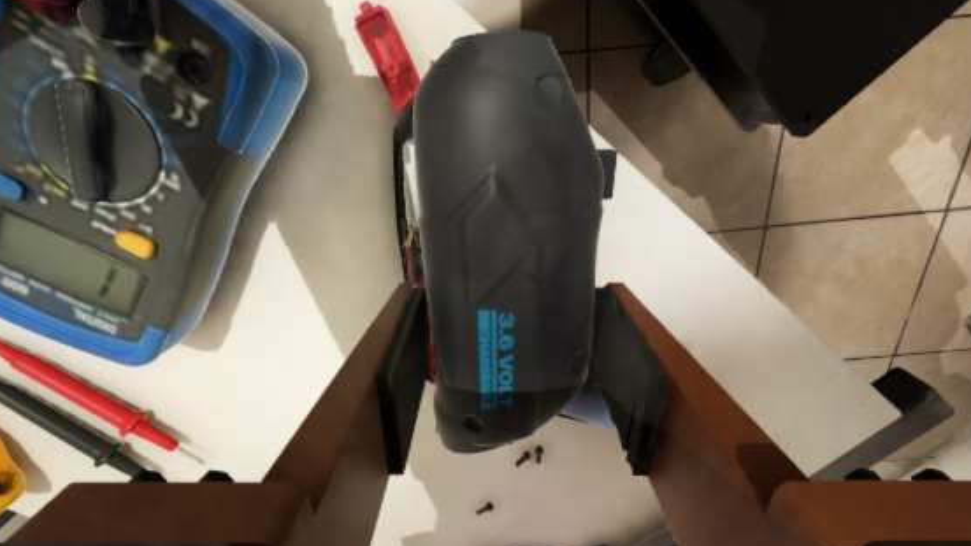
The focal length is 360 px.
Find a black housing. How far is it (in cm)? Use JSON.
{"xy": [487, 95], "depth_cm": 6.9}
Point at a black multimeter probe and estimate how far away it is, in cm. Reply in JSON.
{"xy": [41, 413], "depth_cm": 18.4}
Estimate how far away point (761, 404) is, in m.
0.20
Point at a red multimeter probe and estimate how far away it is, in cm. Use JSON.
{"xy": [127, 422], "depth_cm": 18.3}
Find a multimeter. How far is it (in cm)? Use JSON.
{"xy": [148, 157], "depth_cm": 11.6}
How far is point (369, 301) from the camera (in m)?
0.17
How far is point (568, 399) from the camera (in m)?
0.10
